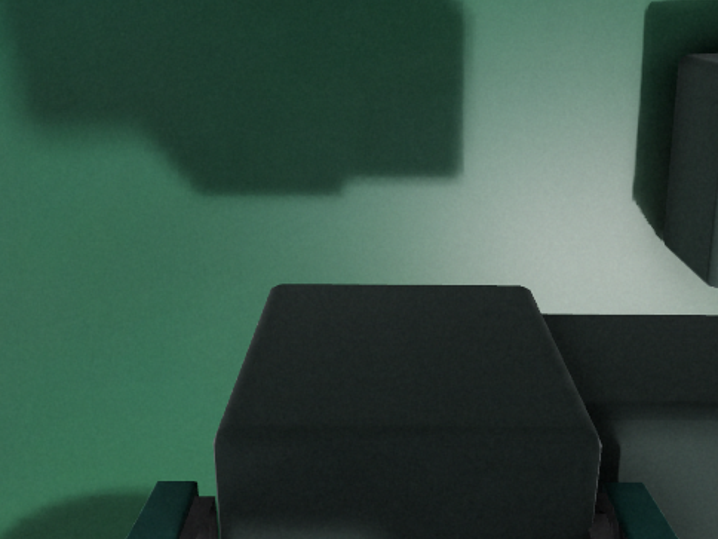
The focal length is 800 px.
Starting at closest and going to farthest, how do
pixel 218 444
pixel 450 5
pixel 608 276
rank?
1. pixel 218 444
2. pixel 450 5
3. pixel 608 276

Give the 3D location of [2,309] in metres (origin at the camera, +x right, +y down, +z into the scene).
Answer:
(-0.091, 0.010, 0.206)

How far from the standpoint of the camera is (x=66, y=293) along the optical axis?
204 millimetres

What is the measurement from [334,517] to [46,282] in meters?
0.152

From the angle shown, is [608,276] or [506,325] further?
[608,276]

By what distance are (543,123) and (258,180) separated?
69 mm

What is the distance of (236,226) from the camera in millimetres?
196

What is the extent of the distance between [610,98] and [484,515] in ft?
0.445

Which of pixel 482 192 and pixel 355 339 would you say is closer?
pixel 355 339

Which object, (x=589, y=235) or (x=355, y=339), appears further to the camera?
(x=589, y=235)

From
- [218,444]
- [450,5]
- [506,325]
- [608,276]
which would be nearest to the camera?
[218,444]

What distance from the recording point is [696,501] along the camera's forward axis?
8.5 cm

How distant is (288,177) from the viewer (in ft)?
0.629

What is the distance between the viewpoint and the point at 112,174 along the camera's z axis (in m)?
0.193

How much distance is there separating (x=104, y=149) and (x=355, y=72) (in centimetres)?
6.2

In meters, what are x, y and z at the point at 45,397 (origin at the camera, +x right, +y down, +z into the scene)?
(-0.083, 0.034, 0.214)

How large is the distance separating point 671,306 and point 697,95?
57 millimetres

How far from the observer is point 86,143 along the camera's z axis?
0.190 metres

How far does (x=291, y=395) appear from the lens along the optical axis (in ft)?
0.250

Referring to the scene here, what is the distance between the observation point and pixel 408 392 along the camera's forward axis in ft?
0.251

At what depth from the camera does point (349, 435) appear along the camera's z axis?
7.0cm

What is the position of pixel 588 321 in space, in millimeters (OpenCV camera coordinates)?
(30, 7, 102)
